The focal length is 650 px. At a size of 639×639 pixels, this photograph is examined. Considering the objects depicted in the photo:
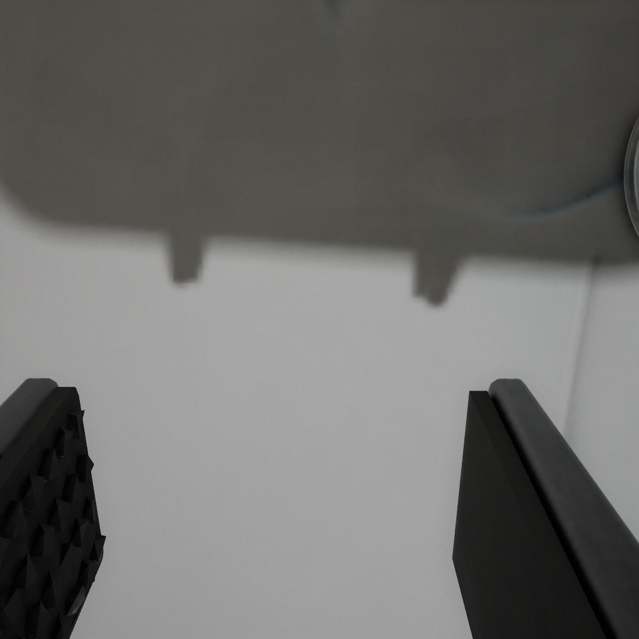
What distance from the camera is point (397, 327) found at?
0.135 meters

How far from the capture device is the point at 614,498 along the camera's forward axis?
0.129m

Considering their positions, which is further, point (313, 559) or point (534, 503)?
point (313, 559)

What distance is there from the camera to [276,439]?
0.138 m

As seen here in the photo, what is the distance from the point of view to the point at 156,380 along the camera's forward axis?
0.142 meters

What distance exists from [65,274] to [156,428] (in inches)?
1.56

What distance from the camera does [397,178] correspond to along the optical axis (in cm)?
13.5

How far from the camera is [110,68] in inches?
5.64

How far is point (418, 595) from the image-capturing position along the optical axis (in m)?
0.134

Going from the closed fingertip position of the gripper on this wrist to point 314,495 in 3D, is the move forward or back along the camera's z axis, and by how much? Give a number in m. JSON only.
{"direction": "forward", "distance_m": 0.059}

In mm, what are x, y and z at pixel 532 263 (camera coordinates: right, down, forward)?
(43, -11, 131)

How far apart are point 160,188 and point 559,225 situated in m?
0.084

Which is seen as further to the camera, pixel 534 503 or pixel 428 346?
pixel 428 346

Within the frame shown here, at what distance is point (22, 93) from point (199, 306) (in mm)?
63

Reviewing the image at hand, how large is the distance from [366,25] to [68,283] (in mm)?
85

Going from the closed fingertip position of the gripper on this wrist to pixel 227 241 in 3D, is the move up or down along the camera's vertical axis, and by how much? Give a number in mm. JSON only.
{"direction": "up", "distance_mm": 35}

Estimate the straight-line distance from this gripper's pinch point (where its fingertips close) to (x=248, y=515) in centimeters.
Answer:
6.6

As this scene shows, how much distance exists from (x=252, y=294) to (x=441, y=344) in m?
0.041

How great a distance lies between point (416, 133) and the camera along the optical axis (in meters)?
0.134

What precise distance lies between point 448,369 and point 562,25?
7.3cm

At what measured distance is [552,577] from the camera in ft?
0.155

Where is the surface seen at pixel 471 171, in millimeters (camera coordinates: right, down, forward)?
(31, -30, 133)

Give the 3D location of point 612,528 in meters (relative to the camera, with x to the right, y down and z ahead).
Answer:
(0.023, 0.016, 0.050)

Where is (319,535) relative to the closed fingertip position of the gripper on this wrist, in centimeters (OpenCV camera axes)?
(0.5, 2.7, 5.9)
